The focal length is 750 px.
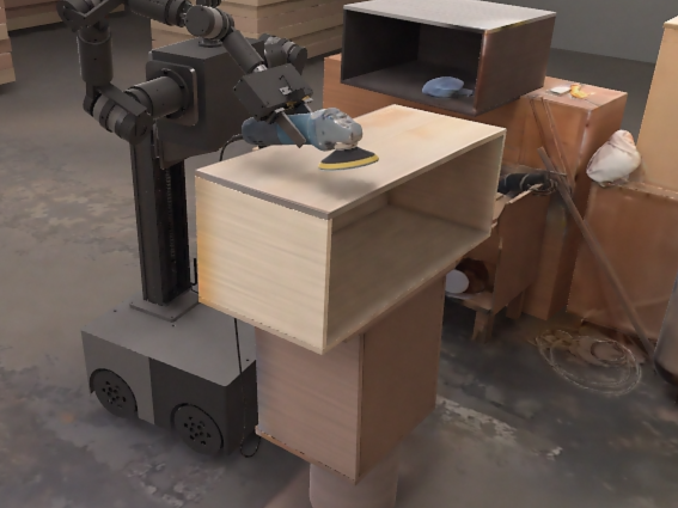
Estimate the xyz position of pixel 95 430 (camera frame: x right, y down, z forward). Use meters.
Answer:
(-0.808, 0.586, 2.457)

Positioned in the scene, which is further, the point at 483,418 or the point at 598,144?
the point at 598,144

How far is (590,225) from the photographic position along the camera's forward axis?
2920 mm

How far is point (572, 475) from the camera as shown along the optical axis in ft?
7.835

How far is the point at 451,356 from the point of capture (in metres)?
2.930

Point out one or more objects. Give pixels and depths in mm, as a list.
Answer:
- white cloth (603,166): 2824 mm
- light blue rounded container (453,87): 2828 mm
- pale wooden box (403,214): 2201 mm
- brown wooden structure (512,268): 2887 mm

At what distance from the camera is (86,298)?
3.178 metres

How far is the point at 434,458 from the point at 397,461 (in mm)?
338

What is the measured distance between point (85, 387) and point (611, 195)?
2.056 m

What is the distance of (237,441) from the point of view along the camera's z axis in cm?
231.3

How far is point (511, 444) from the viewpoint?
250.2 cm

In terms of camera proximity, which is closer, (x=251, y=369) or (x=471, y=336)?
(x=251, y=369)

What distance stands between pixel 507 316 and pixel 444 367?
493 millimetres

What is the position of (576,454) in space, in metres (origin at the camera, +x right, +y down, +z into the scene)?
(0.777, 0.657, 2.472)

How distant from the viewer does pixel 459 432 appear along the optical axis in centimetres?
254.2

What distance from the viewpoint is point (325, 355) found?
1797mm

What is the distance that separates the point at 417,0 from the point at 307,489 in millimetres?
1941

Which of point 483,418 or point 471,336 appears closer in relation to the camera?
point 483,418
